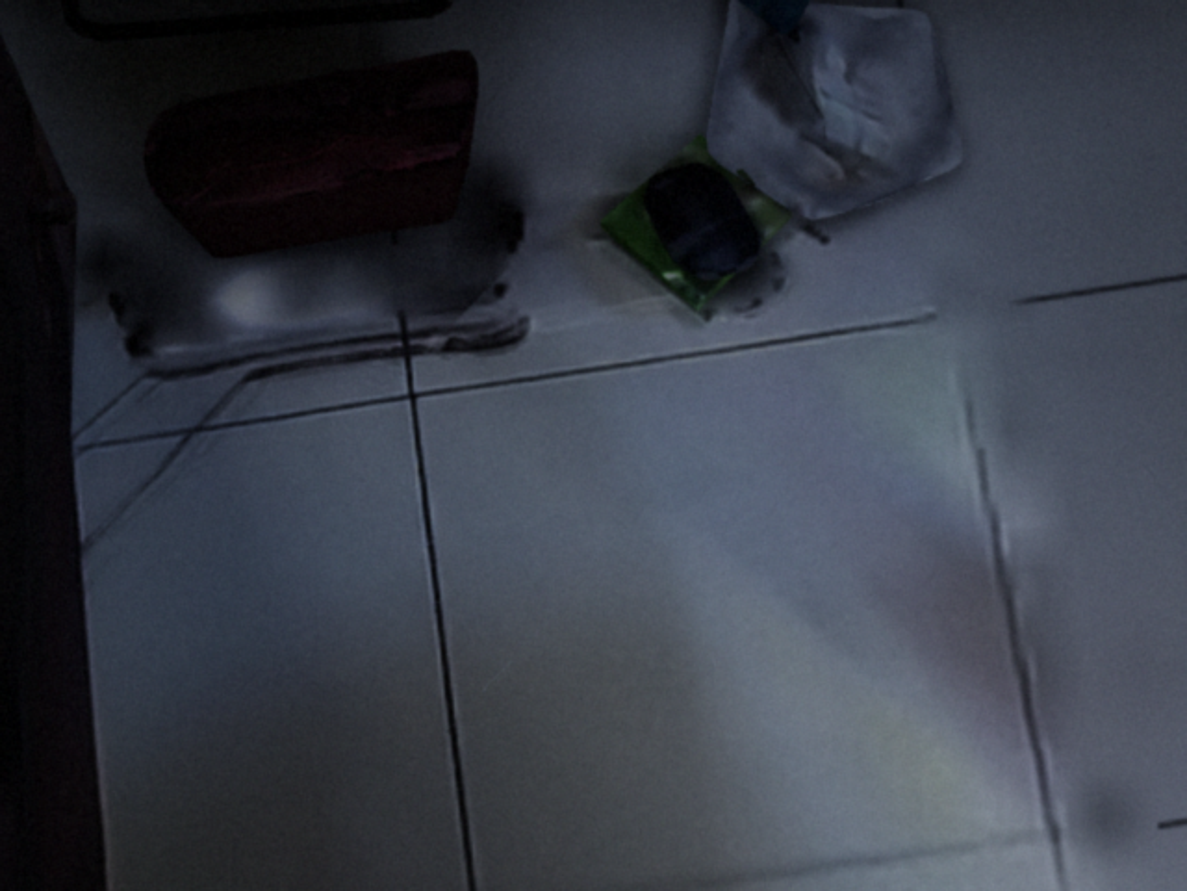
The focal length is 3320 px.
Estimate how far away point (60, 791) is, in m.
2.29
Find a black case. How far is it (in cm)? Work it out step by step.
Position in the image: (713, 247)
Opposite edges: (662, 241), (740, 202)
Apparent size = √((740 - 662)² + (241 - 202)²) = 87 px
Actual size ≈ 6.4 cm
Depth = focal length × actual size / apparent size = 3320 × 6.4 / 87 = 244.2 cm
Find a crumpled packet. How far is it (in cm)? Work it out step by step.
Position in the image: (833, 119)
Opposite edges: (710, 108), (954, 113)
Apparent size = √((954 - 710)² + (113 - 108)²) = 244 px
Actual size ≈ 18.0 cm
Depth = focal length × actual size / apparent size = 3320 × 18.0 / 244 = 244.9 cm
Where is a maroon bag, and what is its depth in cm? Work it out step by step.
Position in the image: (297, 149)
Opposite edges: (152, 190), (472, 132)
Apparent size = √((472 - 152)² + (190 - 132)²) = 325 px
Actual size ≈ 23.3 cm
Depth = focal length × actual size / apparent size = 3320 × 23.3 / 325 = 238.0 cm
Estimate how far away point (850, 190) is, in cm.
243.1
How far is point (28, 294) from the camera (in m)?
2.30
